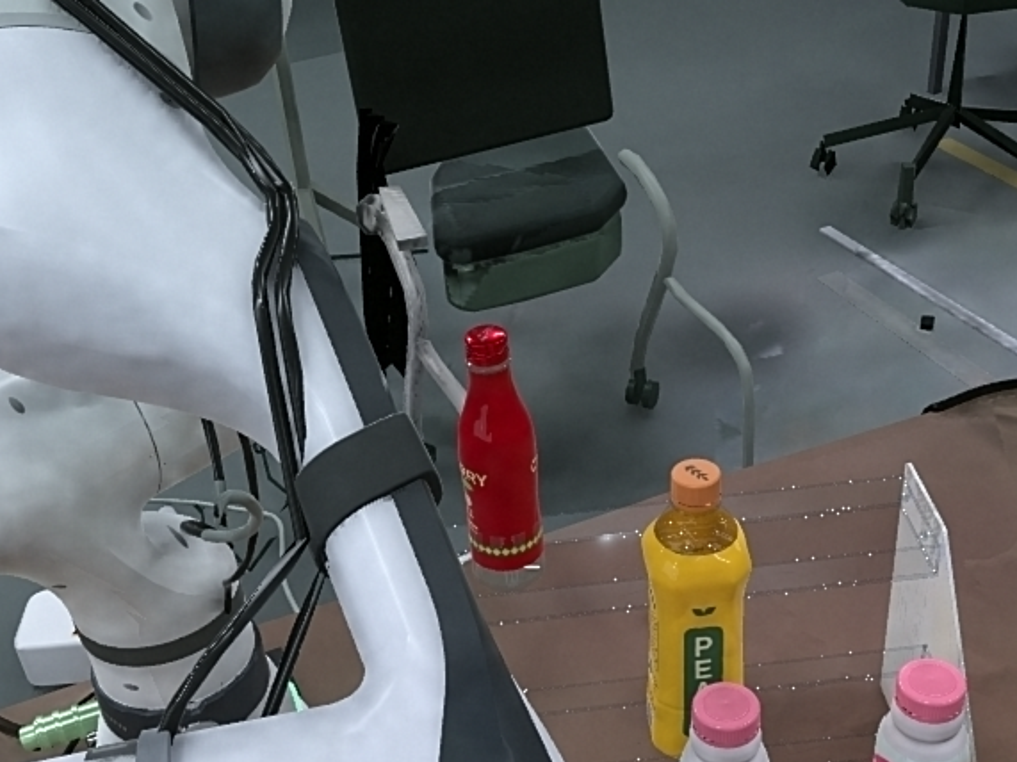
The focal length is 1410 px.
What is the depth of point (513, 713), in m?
0.39
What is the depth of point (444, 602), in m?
0.40
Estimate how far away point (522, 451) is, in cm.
89.0
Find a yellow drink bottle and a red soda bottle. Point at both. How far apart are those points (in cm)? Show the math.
Yellow drink bottle: pixel (706, 599), depth ~ 85.2 cm
Red soda bottle: pixel (497, 554), depth ~ 93.2 cm
Gap across the image ~ 12.9 cm
Depth gap = 93.2 - 85.2 = 8.0 cm
Total distance = sqrt(gap across the image**2 + depth gap**2) = sqrt(12.9**2 + 8.0**2) = 15.2 cm
